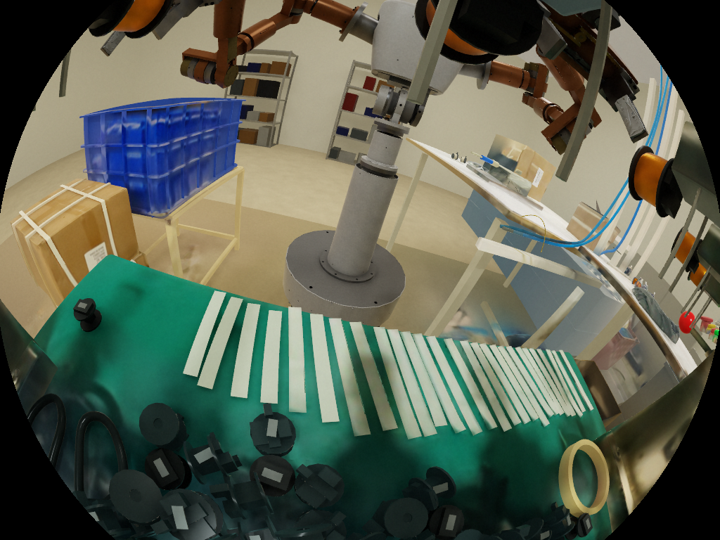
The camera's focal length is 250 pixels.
What's the camera depth reading for the spot at (572, 125) (centimeters)?
32.4 centimeters.

distance from the spot at (285, 427) to the white strip at (241, 361) (centimeters)?
7.7 centimeters.

Which is further into the scene, the white strip at (241, 361) or the spot at (472, 351)?
The spot at (472, 351).

The spot at (275, 325) and the blue plastic crate at (145, 162): which of them is farther from the lens?
The blue plastic crate at (145, 162).

What's the camera's distance to the spot at (285, 427) (centimeters)?
13.4 centimeters.

how far is the spot at (572, 125) from the blue plastic crate at (145, 162) in real life
Give it in centimeters.
110.9 centimeters.

